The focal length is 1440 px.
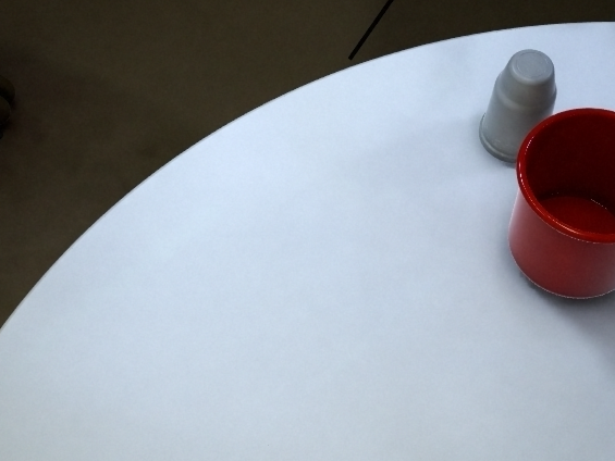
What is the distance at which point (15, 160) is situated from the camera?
178.8 centimetres

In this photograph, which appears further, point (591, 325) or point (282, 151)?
point (282, 151)

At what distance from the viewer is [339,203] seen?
89.4 centimetres

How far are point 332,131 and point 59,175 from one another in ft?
2.997

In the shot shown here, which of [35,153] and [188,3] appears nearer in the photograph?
[35,153]

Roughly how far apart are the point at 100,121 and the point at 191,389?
1045mm

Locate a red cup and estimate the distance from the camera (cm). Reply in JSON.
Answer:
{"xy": [599, 231], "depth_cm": 88.6}

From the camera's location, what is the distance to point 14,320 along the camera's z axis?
844 millimetres

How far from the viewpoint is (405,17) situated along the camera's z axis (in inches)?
76.10

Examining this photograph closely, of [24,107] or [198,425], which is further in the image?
[24,107]

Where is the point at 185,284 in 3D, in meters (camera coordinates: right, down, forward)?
(-0.073, 0.032, 0.860)

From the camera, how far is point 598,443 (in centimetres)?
81.4

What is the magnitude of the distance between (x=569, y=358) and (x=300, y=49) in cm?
111.3

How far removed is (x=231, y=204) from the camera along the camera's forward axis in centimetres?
89.1

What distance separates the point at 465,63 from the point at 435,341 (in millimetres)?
211

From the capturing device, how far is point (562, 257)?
2.698ft

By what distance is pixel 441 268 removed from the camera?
87.2cm

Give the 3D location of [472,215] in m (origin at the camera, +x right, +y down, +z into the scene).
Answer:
(0.103, -0.009, 0.893)
